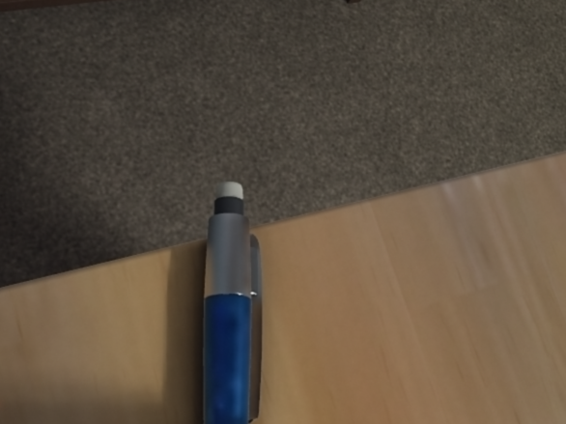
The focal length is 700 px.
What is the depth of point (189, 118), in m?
0.996
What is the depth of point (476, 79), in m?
1.168
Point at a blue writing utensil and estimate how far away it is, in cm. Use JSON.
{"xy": [236, 362], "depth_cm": 14.9}
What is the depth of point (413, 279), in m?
0.180
